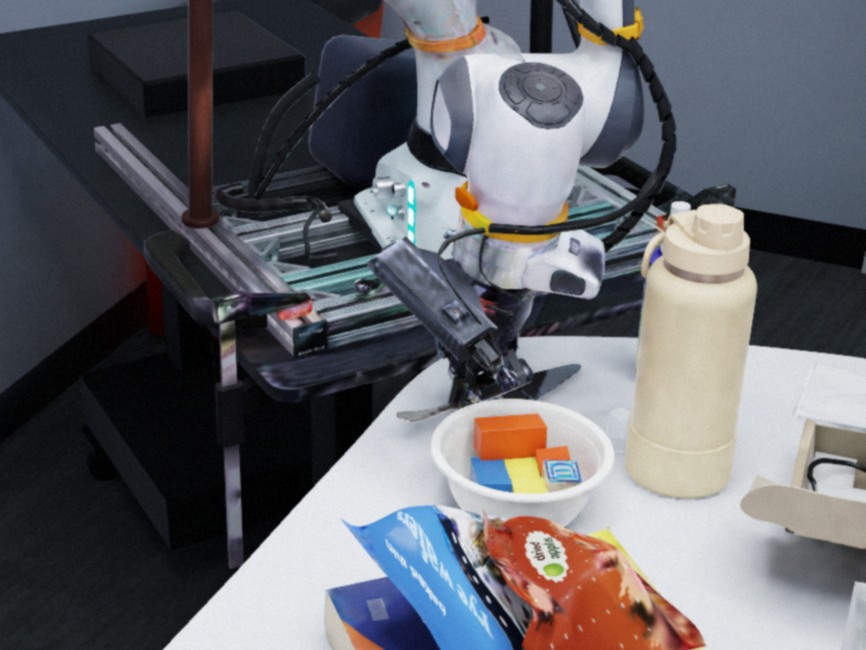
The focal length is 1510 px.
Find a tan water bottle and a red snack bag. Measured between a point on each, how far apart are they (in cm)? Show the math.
Tan water bottle: pixel (681, 337), depth ≈ 125.4 cm
Red snack bag: pixel (582, 606), depth ≈ 99.3 cm
Difference across the image ≈ 21.2 cm
Depth difference = 125.4 - 99.3 = 26.1 cm
Total distance = sqrt(difference across the image^2 + depth difference^2) = sqrt(21.2^2 + 26.1^2) = 33.6 cm
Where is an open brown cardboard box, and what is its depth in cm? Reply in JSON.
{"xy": [784, 506], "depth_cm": 113.4}
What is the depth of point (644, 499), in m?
1.32
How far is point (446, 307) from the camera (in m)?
1.26
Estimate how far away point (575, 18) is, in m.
1.28
